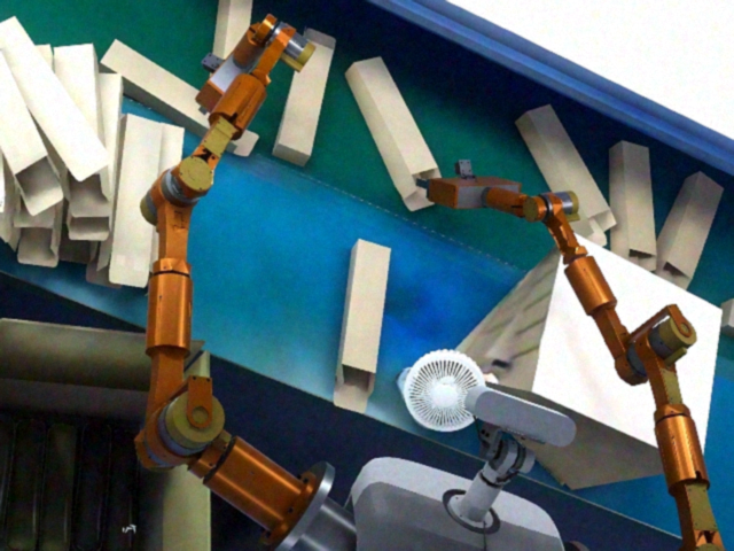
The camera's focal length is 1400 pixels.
Operator: What's the distance between the surface at <205, 21> and the piled carton sleeve at pixel <24, 169> in m?
Robot: 0.62 metres
Operator: What depth would a depth sensor at the camera report for the beige carton sleeve at pixel <305, 111> in m?
Robot: 2.70 metres
Operator: From the camera's point of view, is the surface at <489, 227> more than 2 metres away?
Robot: Yes
Operator: Depth of the surface at <180, 156> from the viewer in m?
Robot: 2.52 metres
